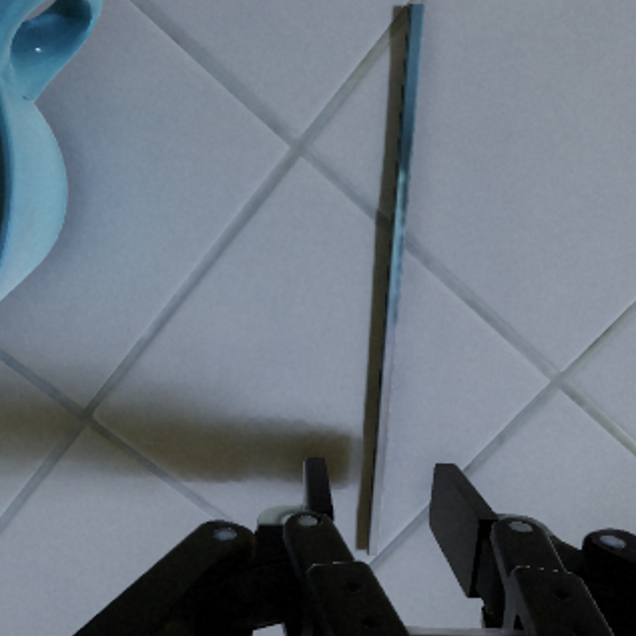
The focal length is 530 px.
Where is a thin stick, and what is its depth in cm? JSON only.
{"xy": [412, 35], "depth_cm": 14.9}
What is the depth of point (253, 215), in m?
0.16
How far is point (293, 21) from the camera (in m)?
0.15
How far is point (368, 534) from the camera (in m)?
0.19
